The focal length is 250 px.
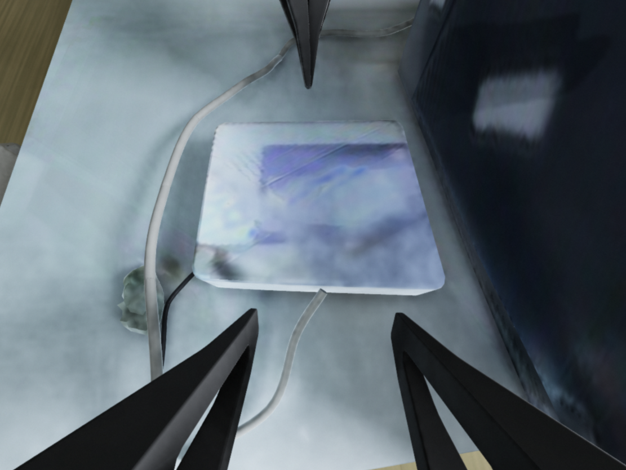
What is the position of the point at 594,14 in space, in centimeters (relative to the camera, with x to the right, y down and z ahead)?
(10.1, -7.9, 8.9)

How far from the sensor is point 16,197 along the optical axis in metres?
0.195

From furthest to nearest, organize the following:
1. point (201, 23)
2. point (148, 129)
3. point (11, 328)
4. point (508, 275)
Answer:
point (201, 23) > point (148, 129) > point (11, 328) > point (508, 275)

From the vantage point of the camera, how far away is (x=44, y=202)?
0.194 m

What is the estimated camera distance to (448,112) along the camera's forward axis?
172 mm

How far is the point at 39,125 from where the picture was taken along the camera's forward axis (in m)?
0.220

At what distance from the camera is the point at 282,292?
0.569 feet

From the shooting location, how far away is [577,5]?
0.304 feet

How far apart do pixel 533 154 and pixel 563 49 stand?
4.1 centimetres

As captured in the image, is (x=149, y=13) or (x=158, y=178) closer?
(x=158, y=178)

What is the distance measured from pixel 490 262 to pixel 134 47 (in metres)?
0.379

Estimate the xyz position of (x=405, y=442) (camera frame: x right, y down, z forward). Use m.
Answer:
(0.053, 0.119, 0.145)

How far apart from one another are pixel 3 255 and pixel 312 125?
0.241 meters

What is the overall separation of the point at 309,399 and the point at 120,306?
0.417 ft

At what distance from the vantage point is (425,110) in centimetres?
19.8

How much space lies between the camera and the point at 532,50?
11.1 centimetres

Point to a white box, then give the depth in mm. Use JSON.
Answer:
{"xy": [289, 178], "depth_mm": 161}

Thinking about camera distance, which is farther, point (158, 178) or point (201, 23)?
point (201, 23)
